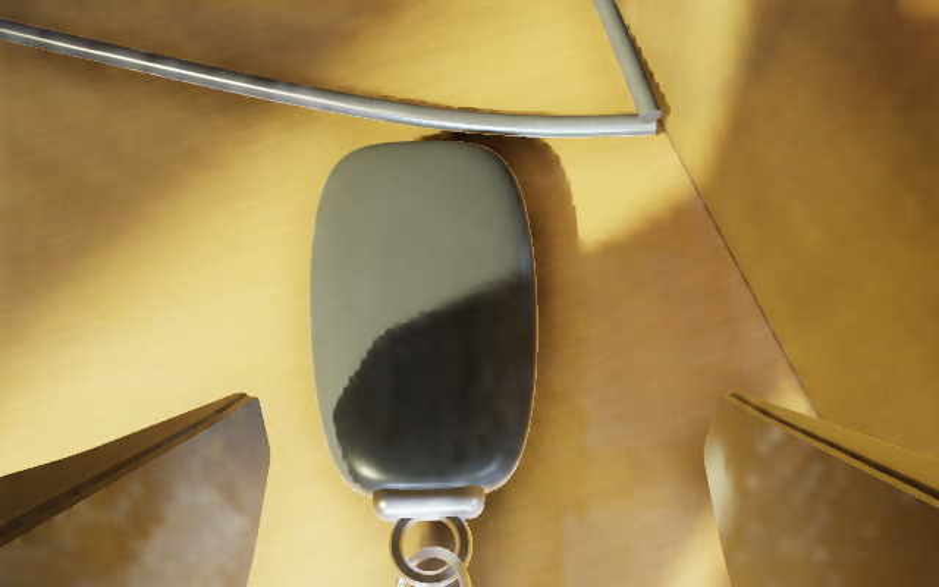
gripper axis vs the thin cord at (401, 116): inside 2.9 centimetres?
a. No
b. Yes
Answer:
b.
Which is nearer to the fingertips of the gripper, pixel (333, 173) or the key fob?
a. the key fob
b. pixel (333, 173)
Answer:
a.
distance gripper fingertips→pixel (480, 247)?
a. 3.3 centimetres
b. 2.2 centimetres
Answer:
a.
Operator question: is pixel (283, 184) to the gripper's left in this view?
a. Yes
b. No
Answer:
a.
